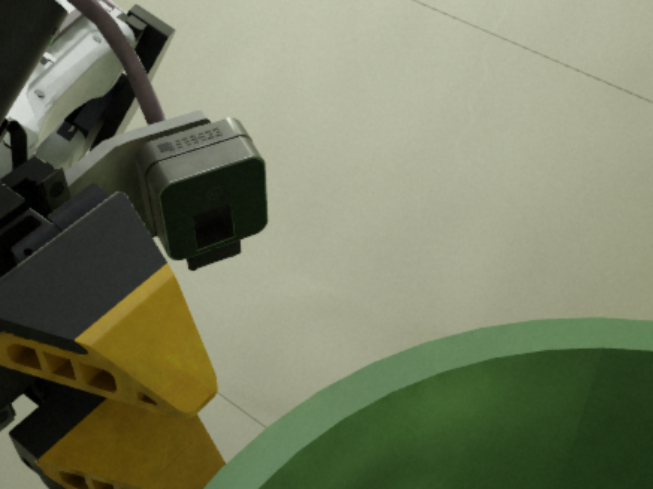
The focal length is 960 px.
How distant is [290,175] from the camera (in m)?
1.32

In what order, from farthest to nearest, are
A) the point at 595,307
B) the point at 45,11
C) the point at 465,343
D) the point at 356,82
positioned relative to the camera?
the point at 356,82 → the point at 595,307 → the point at 45,11 → the point at 465,343

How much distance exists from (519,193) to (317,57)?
1.187ft

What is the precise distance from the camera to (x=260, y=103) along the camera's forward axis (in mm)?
1370

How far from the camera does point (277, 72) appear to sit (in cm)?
137.4

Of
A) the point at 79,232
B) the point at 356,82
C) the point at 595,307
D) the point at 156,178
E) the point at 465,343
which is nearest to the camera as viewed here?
the point at 79,232

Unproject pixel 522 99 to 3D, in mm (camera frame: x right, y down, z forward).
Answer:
(248, -183, 1221)

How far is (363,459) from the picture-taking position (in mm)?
316

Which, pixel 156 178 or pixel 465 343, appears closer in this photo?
pixel 465 343

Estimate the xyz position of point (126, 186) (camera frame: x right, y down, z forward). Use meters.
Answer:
(-0.074, -0.021, 0.359)

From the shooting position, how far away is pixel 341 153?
129.7cm

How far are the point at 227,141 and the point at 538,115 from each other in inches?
36.18

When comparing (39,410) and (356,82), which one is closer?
(39,410)

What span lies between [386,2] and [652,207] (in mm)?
471

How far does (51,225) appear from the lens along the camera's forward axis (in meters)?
0.29

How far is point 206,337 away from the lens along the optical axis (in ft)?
4.25

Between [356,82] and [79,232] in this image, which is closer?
[79,232]

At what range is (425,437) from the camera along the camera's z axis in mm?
327

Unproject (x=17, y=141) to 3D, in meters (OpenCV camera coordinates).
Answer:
(-0.124, -0.041, 0.389)

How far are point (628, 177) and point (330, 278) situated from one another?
15.41 inches

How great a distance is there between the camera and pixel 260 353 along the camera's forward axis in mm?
1257

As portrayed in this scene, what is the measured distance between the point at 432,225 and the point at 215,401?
0.37 metres

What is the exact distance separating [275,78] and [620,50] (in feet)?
1.55
